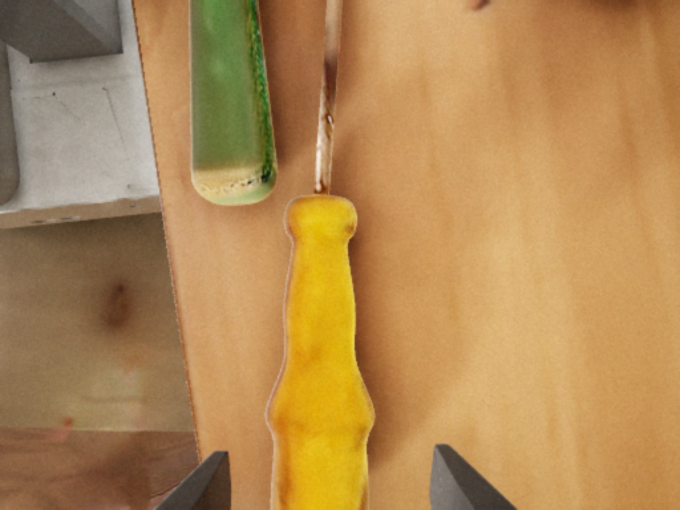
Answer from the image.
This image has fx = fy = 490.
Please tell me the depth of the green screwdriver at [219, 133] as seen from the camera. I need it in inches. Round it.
5 inches
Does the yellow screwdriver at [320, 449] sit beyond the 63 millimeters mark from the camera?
yes
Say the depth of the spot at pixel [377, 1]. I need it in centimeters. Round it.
14 centimeters
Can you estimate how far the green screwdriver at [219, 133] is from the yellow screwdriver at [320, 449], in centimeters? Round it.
8 centimeters
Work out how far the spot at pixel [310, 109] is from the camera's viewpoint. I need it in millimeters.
137 millimeters
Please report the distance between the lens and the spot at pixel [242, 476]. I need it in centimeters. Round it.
14 centimeters
